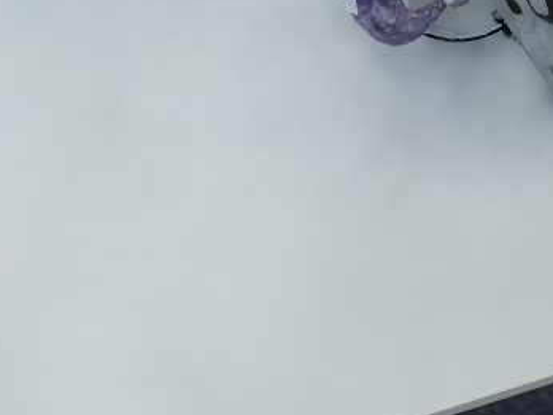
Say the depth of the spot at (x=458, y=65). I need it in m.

4.48 meters.

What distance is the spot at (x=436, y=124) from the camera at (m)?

4.45 meters.

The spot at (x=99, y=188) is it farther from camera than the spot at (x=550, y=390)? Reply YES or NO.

NO.

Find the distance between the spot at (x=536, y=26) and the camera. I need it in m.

4.31 meters.

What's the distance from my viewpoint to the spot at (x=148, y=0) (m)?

4.50 meters.

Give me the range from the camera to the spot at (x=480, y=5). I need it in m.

4.50 meters.

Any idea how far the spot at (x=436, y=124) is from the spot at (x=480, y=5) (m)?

0.16 meters.

